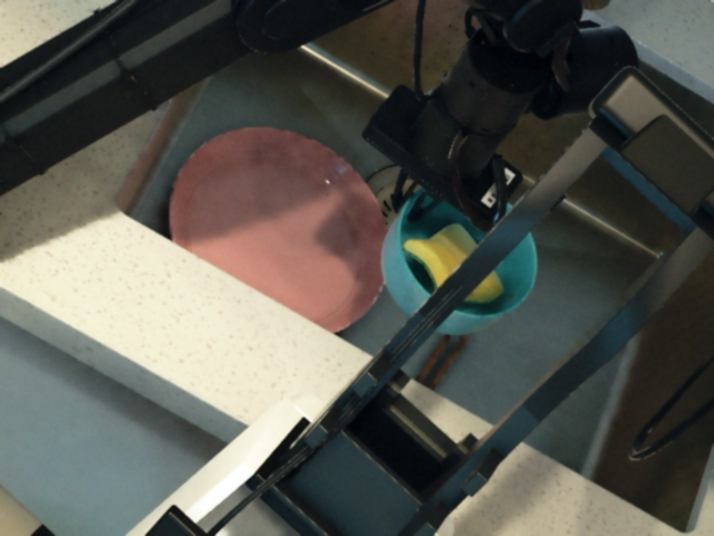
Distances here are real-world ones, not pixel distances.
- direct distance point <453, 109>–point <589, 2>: 0.35 meters.
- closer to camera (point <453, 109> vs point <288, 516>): Point <288, 516>.
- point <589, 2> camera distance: 1.68 meters.
